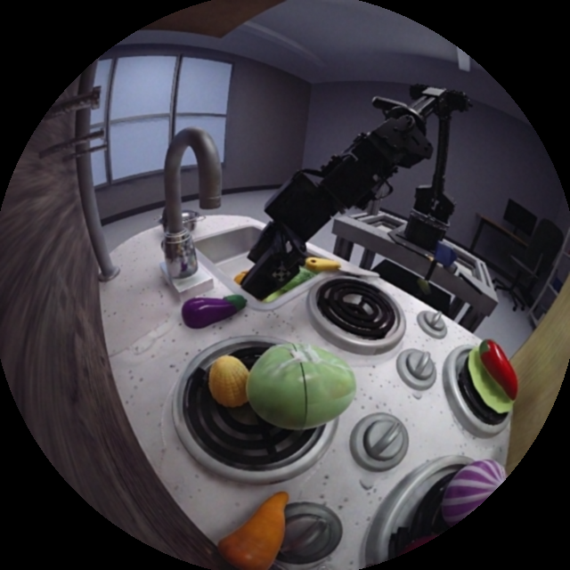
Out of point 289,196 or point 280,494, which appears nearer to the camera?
point 280,494

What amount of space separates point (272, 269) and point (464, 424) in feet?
0.808

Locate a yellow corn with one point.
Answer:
(224, 370)

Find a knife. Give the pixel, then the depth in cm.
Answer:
(312, 265), 30.7 cm

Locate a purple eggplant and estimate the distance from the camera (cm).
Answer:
[208, 308], 20.4 cm

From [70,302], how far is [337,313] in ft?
0.872

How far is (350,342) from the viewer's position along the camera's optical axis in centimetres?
19.2

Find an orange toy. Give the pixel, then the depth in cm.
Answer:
[272, 507], 6.6 cm

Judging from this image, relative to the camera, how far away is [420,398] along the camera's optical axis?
0.484 ft

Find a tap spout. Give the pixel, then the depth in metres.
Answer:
(210, 151), 0.128 metres

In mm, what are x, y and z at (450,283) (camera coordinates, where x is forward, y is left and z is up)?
(334, -354, 3)

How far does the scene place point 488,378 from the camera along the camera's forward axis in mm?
133

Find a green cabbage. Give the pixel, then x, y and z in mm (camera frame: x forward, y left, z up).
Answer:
(282,400), at (90, 1, -58)

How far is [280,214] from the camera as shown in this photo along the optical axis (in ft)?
0.519

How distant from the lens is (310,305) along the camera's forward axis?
9.17 inches

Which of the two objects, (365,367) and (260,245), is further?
(260,245)

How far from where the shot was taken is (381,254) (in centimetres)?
43.6

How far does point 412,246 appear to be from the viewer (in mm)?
392

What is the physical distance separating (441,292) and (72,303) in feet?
2.747

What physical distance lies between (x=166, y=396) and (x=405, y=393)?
22.1cm

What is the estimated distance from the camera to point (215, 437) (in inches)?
4.42

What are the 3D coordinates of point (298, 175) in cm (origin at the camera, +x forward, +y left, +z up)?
(14.2, -1.1, 8.5)

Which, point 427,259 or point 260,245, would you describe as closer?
point 260,245
